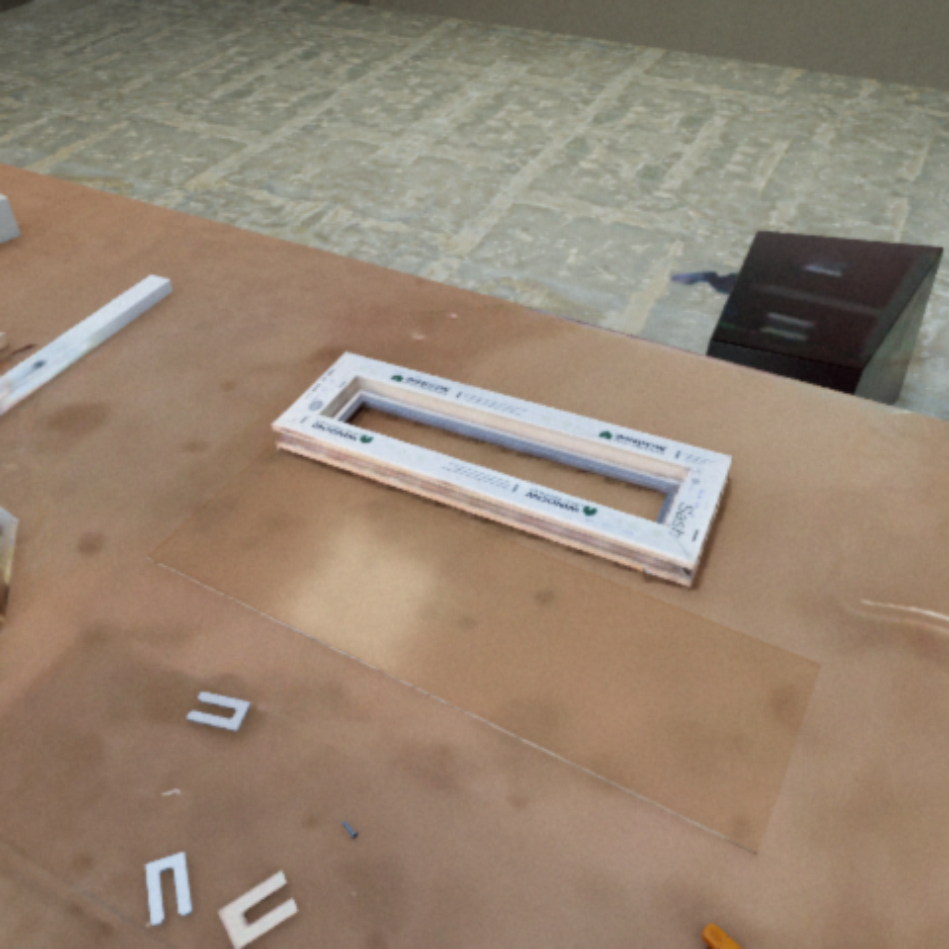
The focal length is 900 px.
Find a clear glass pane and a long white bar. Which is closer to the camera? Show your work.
Clear glass pane: pixel (698, 728), depth ≈ 80.2 cm
Long white bar: pixel (26, 378), depth ≈ 117.0 cm
Compare the depths: 80.2 < 117.0
Closer to the camera: clear glass pane
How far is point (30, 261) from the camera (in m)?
1.441
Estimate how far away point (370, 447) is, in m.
1.031
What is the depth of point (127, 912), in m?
0.695
